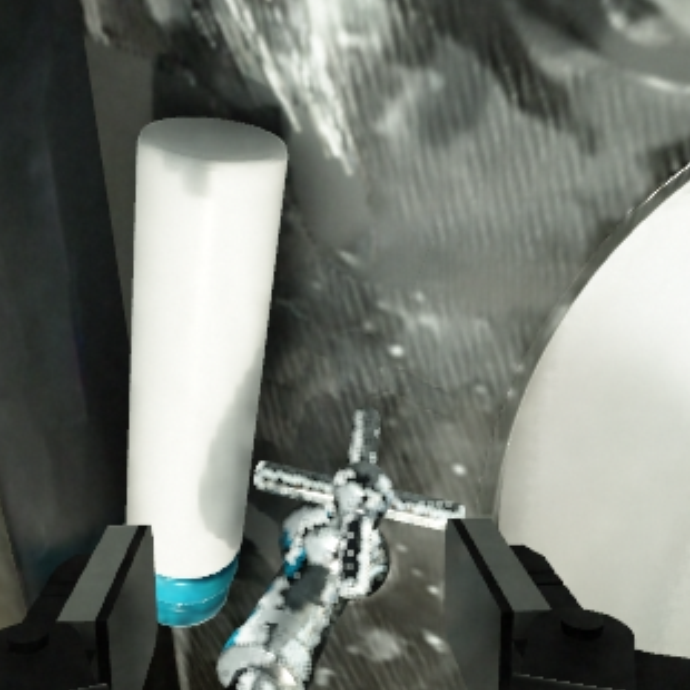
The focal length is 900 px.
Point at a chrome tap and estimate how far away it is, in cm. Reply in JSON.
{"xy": [274, 644], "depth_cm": 25.7}
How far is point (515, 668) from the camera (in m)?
0.116
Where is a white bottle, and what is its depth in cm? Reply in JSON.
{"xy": [232, 250], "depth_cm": 23.6}
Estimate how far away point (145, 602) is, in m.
0.144
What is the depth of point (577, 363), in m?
0.319
